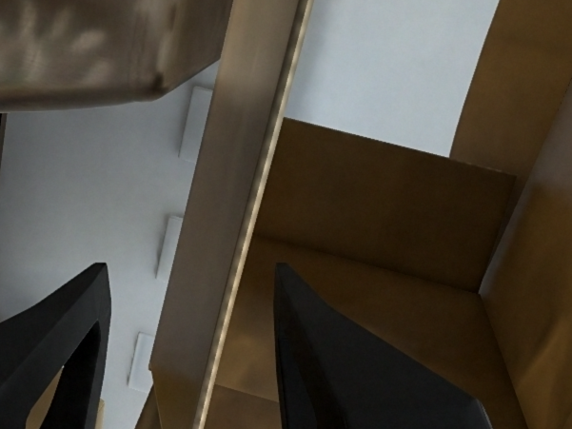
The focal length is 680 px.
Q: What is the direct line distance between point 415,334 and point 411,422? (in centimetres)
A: 36.7
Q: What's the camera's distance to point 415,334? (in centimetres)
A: 44.4
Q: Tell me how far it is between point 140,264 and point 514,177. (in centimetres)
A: 50.2
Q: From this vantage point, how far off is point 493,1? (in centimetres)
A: 71.3
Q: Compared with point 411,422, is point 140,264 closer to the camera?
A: No.
